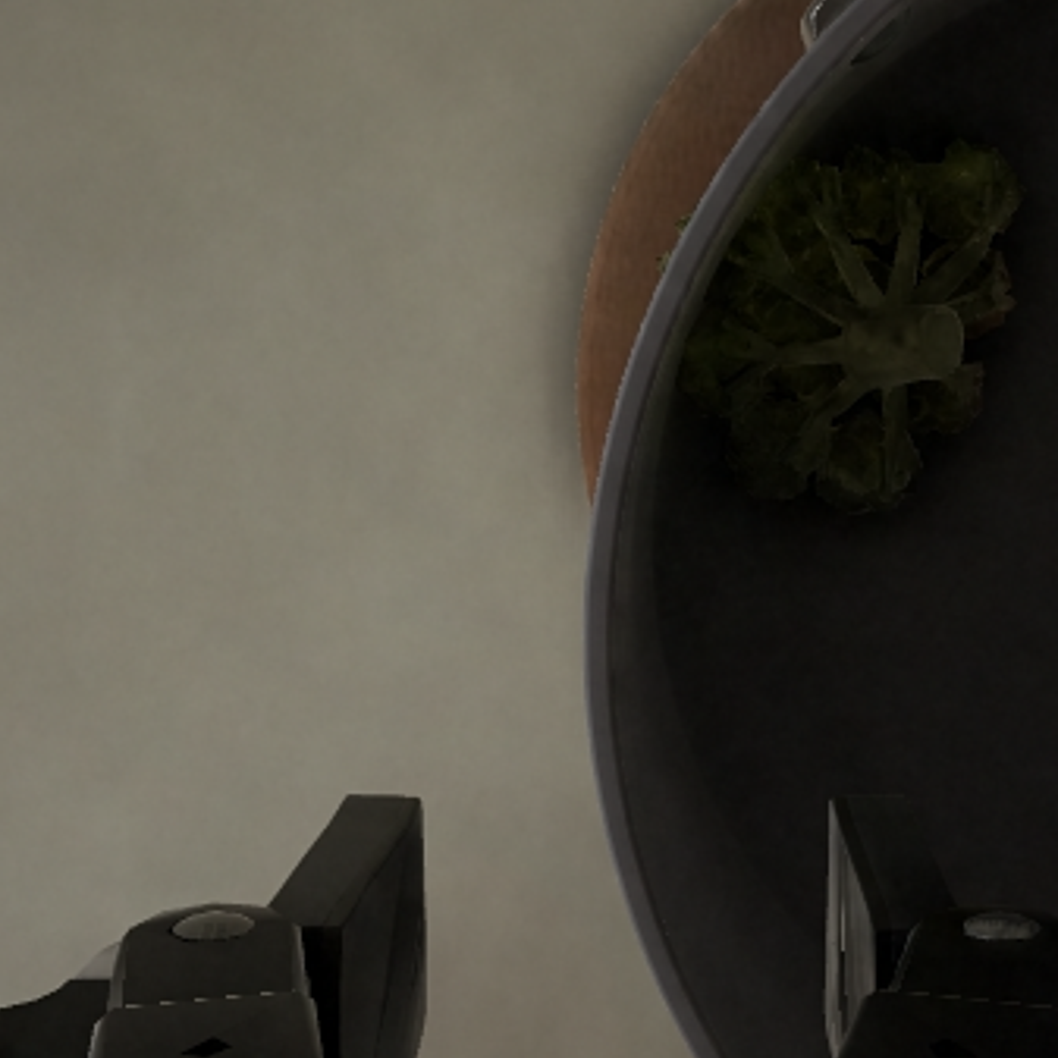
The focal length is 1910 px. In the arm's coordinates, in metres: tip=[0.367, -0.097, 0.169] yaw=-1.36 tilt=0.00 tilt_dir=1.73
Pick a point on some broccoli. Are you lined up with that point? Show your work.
Broccoli: pixel (836, 343)
Going straight down, the gripper lands at: (657, 641)
Error right in the picture ≈ 0.027 m
Error up in the picture ≈ 0.046 m
Picture right, in the arm's axes = (cos(yaw), sin(yaw)) = (cos(-1.36), sin(-1.36)) = (0.209, -0.978)
Picture up, in the arm's axes = (-sin(yaw), cos(yaw)) = (0.978, 0.209)
Move = error right × picture right + error up × picture up = 0.027 × (0.209, -0.978) + 0.046 × (0.978, 0.209) = (0.051, -0.017) m
New position = tip + move = (0.367, -0.097) + (0.051, -0.017) = (0.418, -0.114) m
Length of the move = √(0.051² + (-0.017)²) = 0.054 m
Lined up (within 0.02 m)? 0.054 ≥ 0.02, so no
